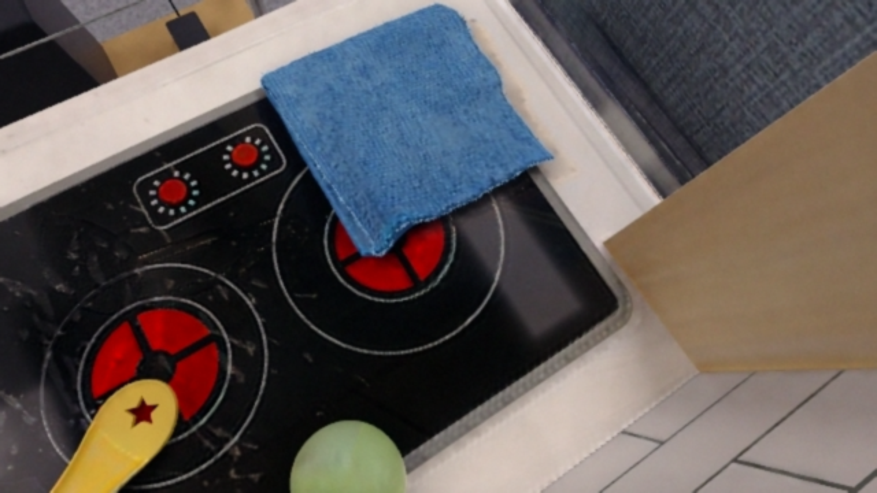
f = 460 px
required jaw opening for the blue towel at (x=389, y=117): 10.9 centimeters.
